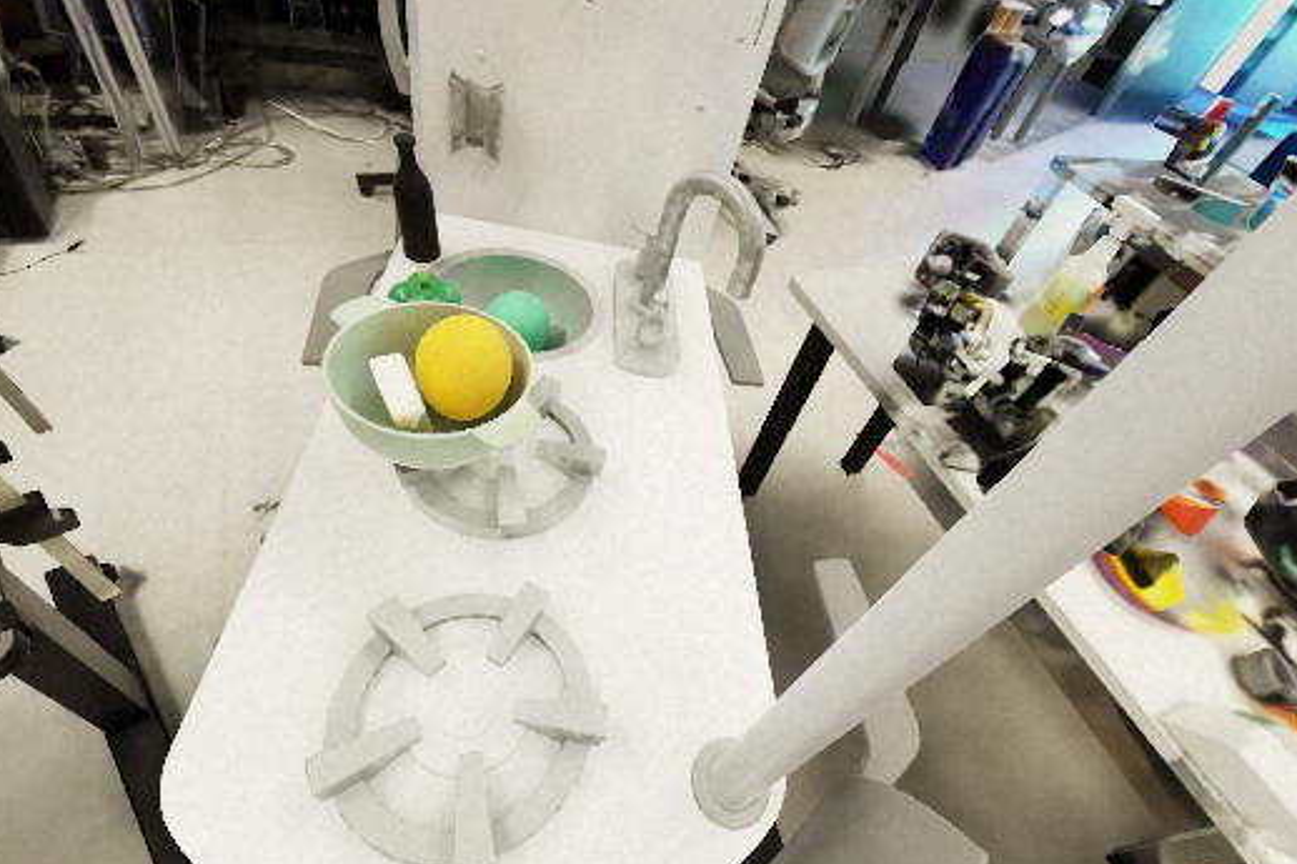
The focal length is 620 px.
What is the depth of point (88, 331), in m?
1.501
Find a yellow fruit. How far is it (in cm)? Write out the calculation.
Position in the image: (449, 379)
Endpoints: (463, 316), (463, 420)
Size in the image = 420 - 316 = 104 px
Physical size: about 6.4 cm
Depth = focal length * physical size / size in the image = 620 * 6.4 / 104 = 38.2 cm
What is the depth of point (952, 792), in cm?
122.7
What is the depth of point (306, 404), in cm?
150.0
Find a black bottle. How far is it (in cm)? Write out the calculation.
Position in the image: (419, 209)
Endpoints: (403, 132), (424, 262)
Size in the image = sqrt((424 - 403)^2 + (262 - 132)^2) = 132 px
Physical size: about 10.8 cm
Depth = focal length * physical size / size in the image = 620 * 10.8 / 132 = 50.7 cm
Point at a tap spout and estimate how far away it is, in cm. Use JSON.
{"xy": [739, 206], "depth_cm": 44.3}
